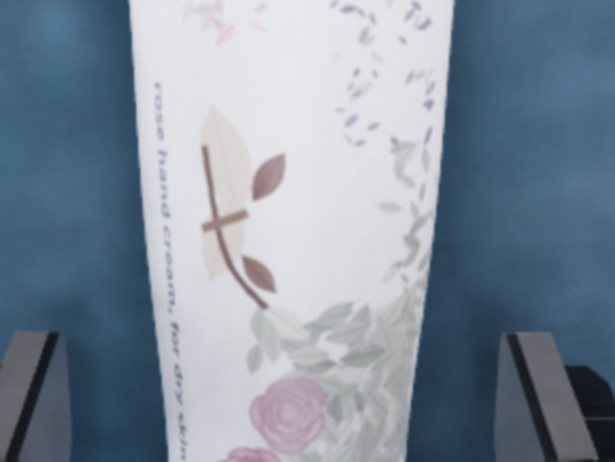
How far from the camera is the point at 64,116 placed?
9.05 inches

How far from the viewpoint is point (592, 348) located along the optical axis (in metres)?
0.248

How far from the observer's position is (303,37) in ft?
0.673

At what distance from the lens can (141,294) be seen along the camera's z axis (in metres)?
0.243

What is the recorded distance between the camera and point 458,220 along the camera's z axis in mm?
238

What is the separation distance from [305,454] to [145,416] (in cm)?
4.4

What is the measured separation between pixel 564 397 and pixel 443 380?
60mm

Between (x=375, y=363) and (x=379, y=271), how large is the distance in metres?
0.015

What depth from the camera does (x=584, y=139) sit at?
23.3cm

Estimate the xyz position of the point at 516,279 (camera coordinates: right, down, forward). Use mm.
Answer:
(35, 8, 243)

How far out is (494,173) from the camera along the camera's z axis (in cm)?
23.5

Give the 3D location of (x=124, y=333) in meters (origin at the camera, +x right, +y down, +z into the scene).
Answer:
(-0.031, 0.017, 0.246)

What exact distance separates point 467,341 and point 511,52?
5.1 cm

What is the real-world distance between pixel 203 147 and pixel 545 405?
6.1 centimetres

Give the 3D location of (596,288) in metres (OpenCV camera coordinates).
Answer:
(0.049, 0.010, 0.243)

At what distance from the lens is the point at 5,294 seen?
24.2 cm

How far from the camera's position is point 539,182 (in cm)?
23.6
